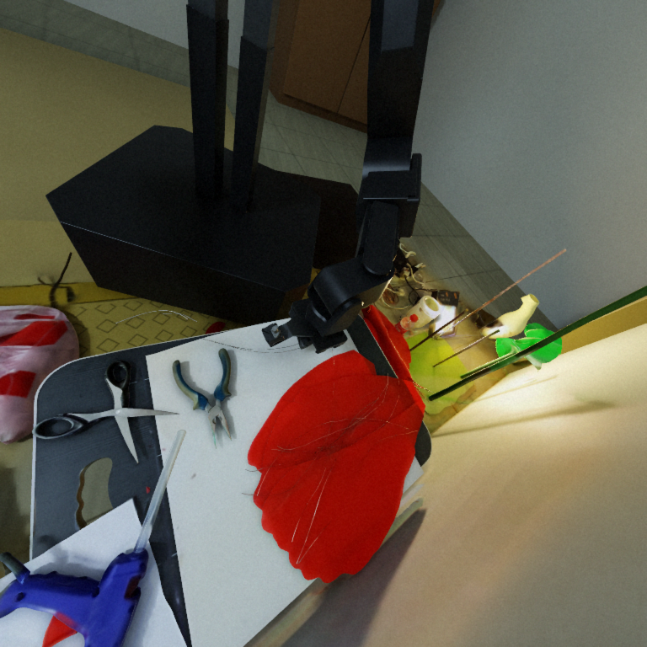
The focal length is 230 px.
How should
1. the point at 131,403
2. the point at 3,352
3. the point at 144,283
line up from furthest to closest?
the point at 144,283
the point at 3,352
the point at 131,403

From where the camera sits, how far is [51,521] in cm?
26.8

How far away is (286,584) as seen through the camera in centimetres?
30.8

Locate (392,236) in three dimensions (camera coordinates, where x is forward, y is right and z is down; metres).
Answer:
(0.349, 0.104, -0.132)

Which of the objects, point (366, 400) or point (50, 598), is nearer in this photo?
point (50, 598)

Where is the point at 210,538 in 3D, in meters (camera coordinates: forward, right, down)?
(0.304, -0.149, 0.283)

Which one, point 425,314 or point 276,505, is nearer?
point 276,505

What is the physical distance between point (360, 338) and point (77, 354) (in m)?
0.676

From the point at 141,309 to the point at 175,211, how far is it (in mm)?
295

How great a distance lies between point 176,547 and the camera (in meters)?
0.289

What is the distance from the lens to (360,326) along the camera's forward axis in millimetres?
621

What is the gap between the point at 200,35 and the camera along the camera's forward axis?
435 millimetres

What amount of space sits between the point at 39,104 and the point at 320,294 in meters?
1.570

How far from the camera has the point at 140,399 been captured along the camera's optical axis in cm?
35.9

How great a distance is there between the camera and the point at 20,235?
25.84 inches

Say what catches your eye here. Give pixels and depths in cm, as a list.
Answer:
- blue glue gun [115,603]: 24.0 cm
- black handled scissors [122,403]: 34.1 cm
- red petal [361,526]: 36.9 cm
- white paper sheet [105,534]: 27.6 cm

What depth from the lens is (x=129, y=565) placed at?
0.843ft

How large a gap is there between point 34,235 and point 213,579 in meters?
0.984
